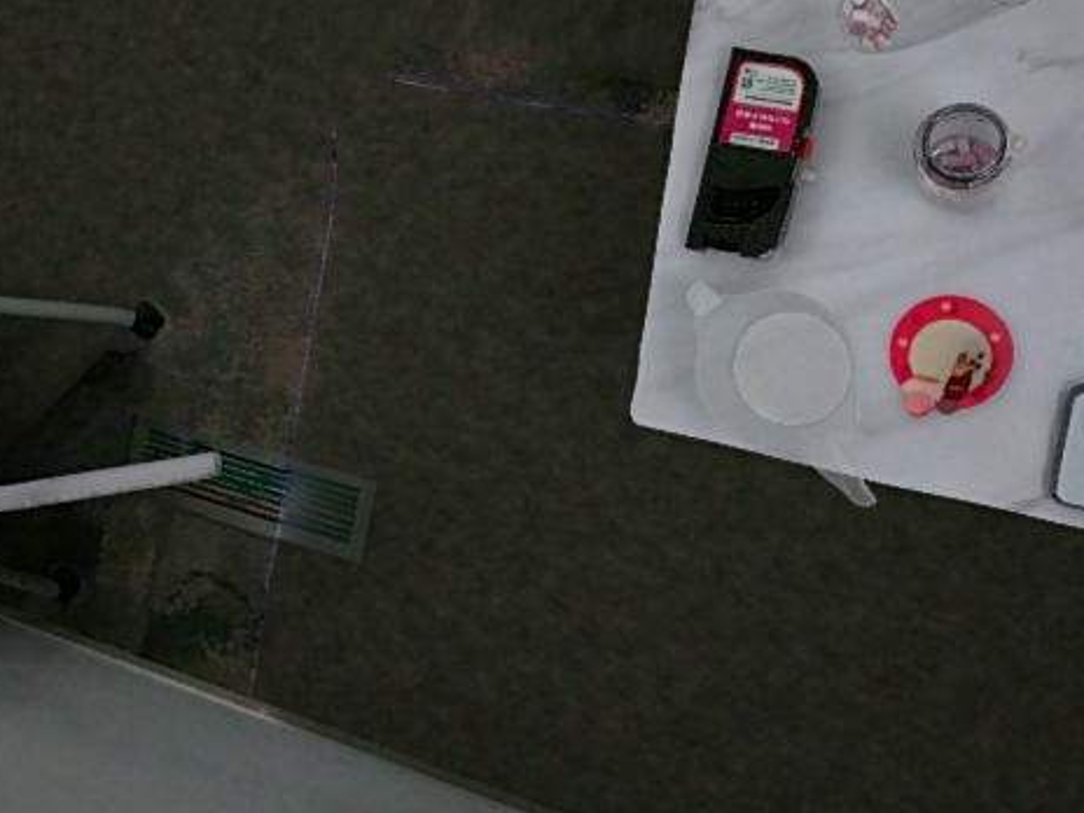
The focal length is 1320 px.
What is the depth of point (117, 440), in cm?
250.5
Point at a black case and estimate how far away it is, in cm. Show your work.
Position in the image: (732, 183)
Opposite edges: (735, 254), (782, 56)
Size in the image = √((782 - 735)² + (254 - 56)²) = 204 px
Real size ≈ 20.9 cm
Depth = focal length · real size / size in the image = 1320 · 20.9 / 204 = 135.2 cm
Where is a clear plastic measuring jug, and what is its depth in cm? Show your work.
Position in the image: (790, 363)
Opposite edges: (703, 403), (859, 384)
Size in the image = √((859 - 703)² + (403 - 384)²) = 157 px
Real size ≈ 15.7 cm
Depth = focal length · real size / size in the image = 1320 · 15.7 / 157 = 132.0 cm
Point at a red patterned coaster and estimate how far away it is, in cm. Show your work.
Position in the image: (942, 370)
Opposite edges: (932, 296), (969, 407)
Size in the image = √((969 - 932)² + (407 - 296)²) = 117 px
Real size ≈ 11.4 cm
Depth = focal length · real size / size in the image = 1320 · 11.4 / 117 = 128.6 cm
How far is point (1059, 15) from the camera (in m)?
1.29
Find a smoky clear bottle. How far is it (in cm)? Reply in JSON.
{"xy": [975, 117], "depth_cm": 122.1}
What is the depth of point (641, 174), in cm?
216.8
